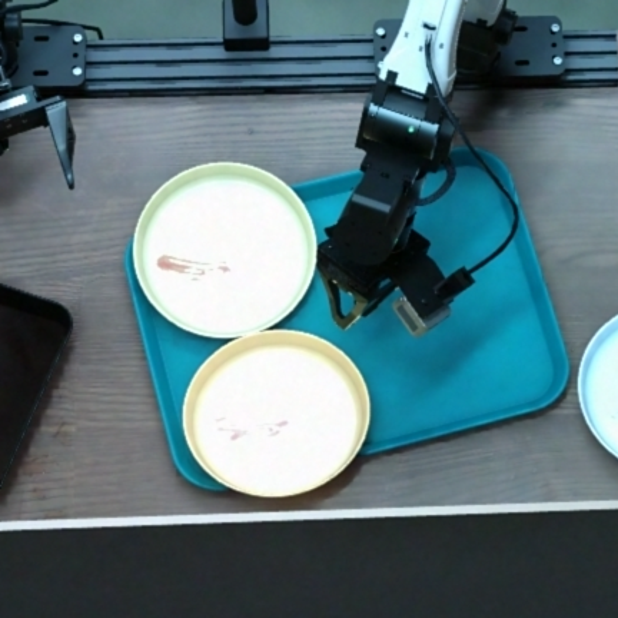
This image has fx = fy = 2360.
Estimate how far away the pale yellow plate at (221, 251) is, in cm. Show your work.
Actual span ≈ 18.0 cm
Opposite edges: (224, 163), (224, 337)
Span in the image = 337 − 163 = 174 px
Distance = focal length × actual span ÷ span in the image = 2360 × 18.0 ÷ 174 = 244.1 cm
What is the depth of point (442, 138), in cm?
215.9
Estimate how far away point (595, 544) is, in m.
1.449
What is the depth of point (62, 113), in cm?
220.9
